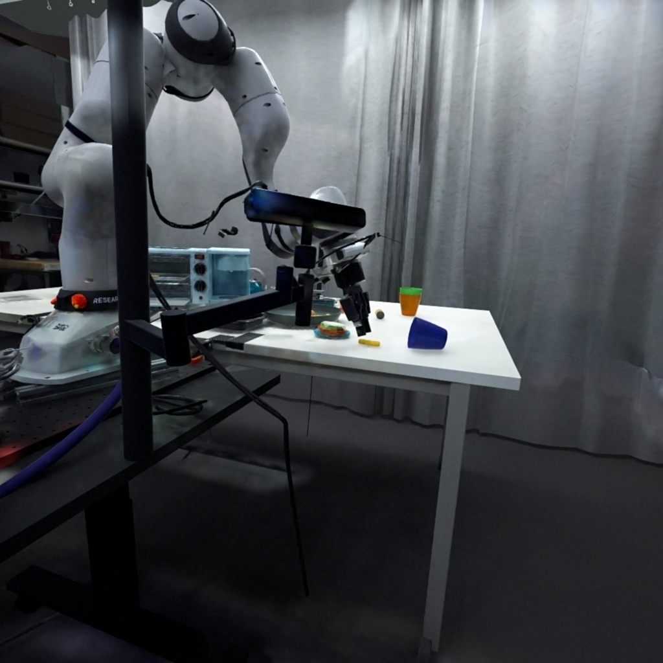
sensor-to-blue cup at (421,333) distance:
0.92 meters.
distance from camera to the spot at pixel (341,493):
1.60 meters.
camera-to-spot at pixel (499,392) distance:
2.09 meters.
distance between the spot at pixel (419,116) and the blue cup at (421,333):
1.46 meters.
distance from camera to the spot at pixel (419,116):
1.92 meters.
which farther the spot at pixel (19,209) vs the spot at pixel (526,298):
The spot at pixel (526,298).
estimated depth of the spot at pixel (447,524):
0.88 meters.
camera range to the spot at pixel (486,485):
1.70 meters.
